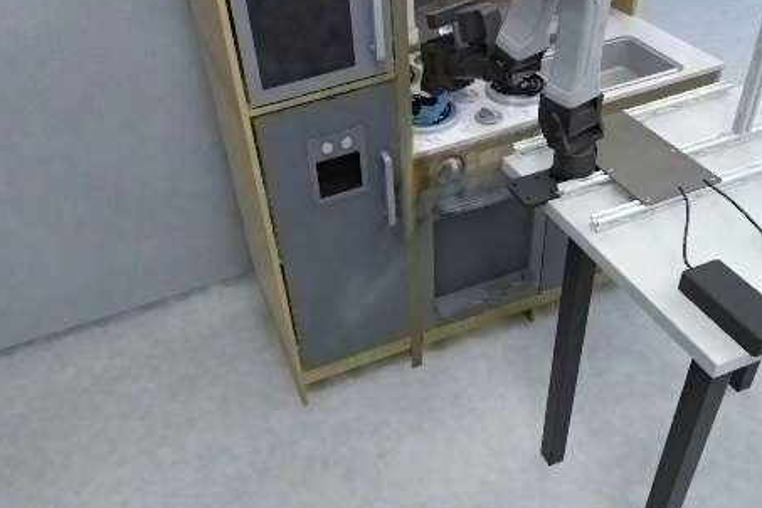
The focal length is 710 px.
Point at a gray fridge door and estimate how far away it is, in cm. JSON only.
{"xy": [337, 199], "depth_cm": 132.1}
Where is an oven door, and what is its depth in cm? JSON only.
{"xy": [475, 232], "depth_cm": 151.2}
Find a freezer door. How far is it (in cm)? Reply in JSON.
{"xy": [298, 26], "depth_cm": 110.3}
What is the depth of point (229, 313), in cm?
190.8
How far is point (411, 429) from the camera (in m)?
1.562
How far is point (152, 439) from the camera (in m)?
1.622
